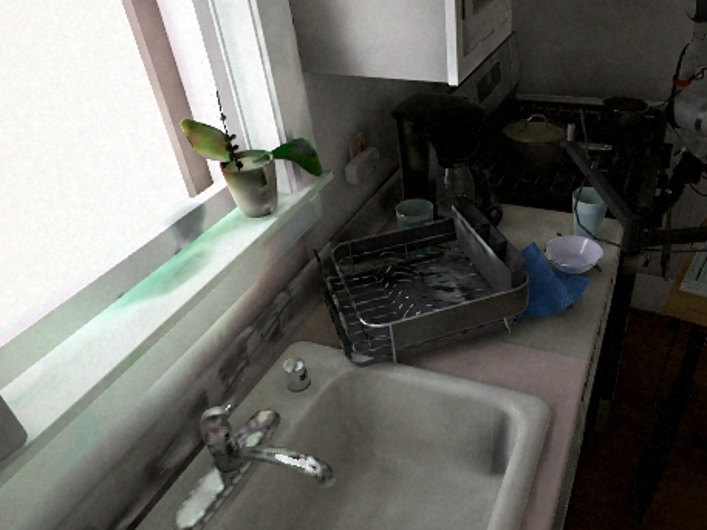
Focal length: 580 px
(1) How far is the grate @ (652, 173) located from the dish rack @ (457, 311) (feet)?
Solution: About 3.0 ft
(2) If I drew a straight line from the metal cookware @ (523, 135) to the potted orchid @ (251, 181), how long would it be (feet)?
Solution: About 3.0 ft
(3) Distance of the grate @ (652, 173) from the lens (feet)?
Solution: About 5.5 ft
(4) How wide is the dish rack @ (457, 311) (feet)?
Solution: About 1.4 ft
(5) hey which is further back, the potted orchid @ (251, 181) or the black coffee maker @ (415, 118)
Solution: The black coffee maker
